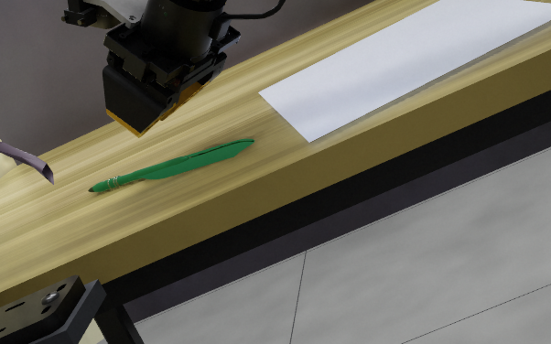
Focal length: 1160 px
Depth-wise, the surface at (339, 285) or the green feather quill pen @ (169, 166): which comes first?
Answer: The green feather quill pen @ (169, 166)
Could you estimate how far the white paper sheet @ (434, 38) is from the camera?
Answer: 95.0 centimeters
what depth is the surface at (301, 209) at
Answer: 83.5 centimeters
Which is closer to where the photo was taken from, the surface at (505, 296) or the surface at (225, 133)?
Answer: The surface at (225, 133)
What is the true 3D distance from the white paper sheet @ (434, 38) to the green feather quill pen @ (169, 166)?
Answer: 24.2 centimeters
Check if the surface at (185, 3) is closer to camera than the surface at (52, 194). Answer yes or no.
Answer: Yes
please estimate depth for the surface at (534, 263)
Answer: 234.3 centimeters
Give me the direct distance from the surface at (185, 3) to the surface at (301, 209).
Answer: 18.1 centimeters
